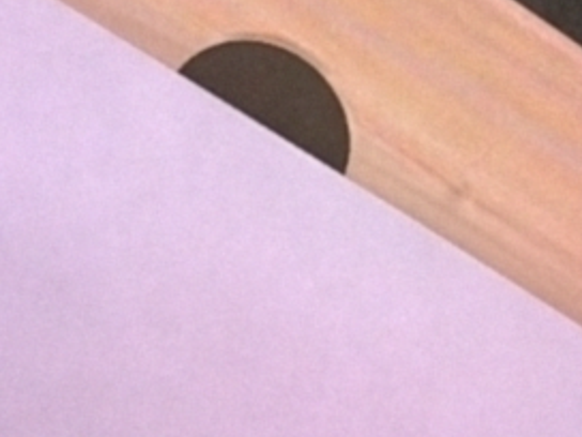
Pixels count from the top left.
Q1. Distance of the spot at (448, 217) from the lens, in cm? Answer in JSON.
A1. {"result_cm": 41.9}

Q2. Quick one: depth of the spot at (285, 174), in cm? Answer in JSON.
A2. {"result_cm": 37.7}

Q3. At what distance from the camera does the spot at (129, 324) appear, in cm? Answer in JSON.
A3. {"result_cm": 35.2}

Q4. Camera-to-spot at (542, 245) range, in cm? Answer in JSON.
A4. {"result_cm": 42.7}

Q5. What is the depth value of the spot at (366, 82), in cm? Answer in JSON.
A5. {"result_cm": 42.4}

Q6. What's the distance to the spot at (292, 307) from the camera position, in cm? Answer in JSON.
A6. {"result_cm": 36.7}

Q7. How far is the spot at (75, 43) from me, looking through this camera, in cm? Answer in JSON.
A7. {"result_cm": 36.9}

